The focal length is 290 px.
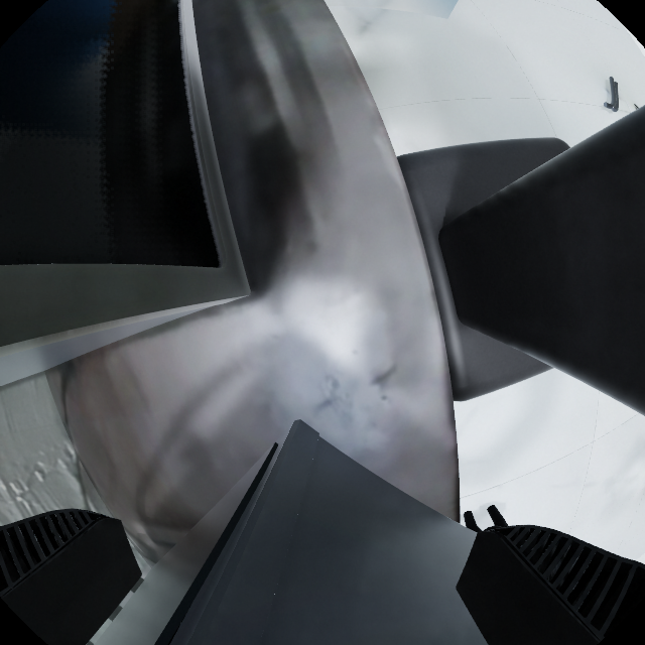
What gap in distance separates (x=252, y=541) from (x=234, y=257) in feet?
0.570

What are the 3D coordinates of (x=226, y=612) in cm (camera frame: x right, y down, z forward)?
(-3.3, 10.1, 6.1)

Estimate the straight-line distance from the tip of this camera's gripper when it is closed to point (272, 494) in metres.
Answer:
0.073

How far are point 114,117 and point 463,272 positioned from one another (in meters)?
0.407

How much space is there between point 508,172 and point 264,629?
0.619m

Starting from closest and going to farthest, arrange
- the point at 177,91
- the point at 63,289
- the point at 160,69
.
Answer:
the point at 63,289
the point at 160,69
the point at 177,91

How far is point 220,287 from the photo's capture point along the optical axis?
165 mm

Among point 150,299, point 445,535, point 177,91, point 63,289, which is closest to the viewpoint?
point 63,289

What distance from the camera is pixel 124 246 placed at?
3.68 inches

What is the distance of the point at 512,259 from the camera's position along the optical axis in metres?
0.226

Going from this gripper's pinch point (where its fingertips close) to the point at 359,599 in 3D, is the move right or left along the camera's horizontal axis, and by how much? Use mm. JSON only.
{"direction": "right", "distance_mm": 26}

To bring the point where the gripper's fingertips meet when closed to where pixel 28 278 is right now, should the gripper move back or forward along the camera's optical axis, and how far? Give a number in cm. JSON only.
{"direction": "back", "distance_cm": 2.1}

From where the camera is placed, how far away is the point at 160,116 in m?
0.126

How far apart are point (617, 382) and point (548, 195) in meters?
0.132

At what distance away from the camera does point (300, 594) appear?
0.284 ft

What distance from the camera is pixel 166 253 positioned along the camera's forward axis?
4.81 inches

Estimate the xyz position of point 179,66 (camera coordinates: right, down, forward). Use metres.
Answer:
(-0.116, -0.209, 0.152)

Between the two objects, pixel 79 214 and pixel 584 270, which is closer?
pixel 79 214

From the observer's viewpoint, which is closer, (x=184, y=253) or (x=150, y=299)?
(x=150, y=299)

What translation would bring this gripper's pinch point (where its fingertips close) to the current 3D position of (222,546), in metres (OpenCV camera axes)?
(-0.038, 0.044, 0.031)

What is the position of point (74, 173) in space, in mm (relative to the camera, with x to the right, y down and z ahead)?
(-88, -53, 67)

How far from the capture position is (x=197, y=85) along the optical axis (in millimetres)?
176

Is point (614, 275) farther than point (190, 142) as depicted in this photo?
No

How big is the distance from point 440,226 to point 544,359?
0.962 ft

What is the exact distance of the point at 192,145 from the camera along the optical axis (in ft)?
0.544

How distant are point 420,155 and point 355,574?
54.5 cm

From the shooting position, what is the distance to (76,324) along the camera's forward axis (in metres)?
0.063
